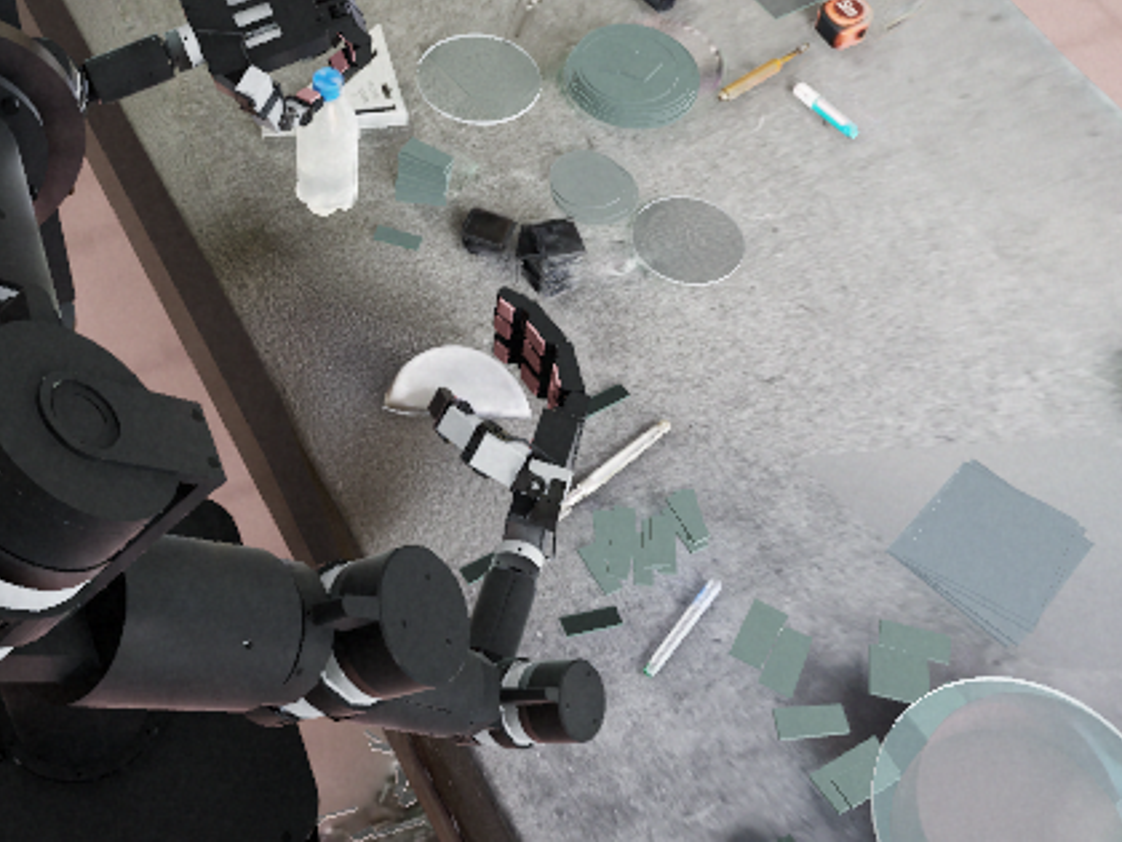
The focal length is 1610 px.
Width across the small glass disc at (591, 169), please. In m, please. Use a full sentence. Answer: The width of the small glass disc at (591, 169) is 0.1 meters.
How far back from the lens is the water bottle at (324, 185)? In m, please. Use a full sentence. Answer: The water bottle at (324, 185) sits 1.9 meters from the camera.
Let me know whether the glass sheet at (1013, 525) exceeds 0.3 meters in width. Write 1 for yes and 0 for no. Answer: 0
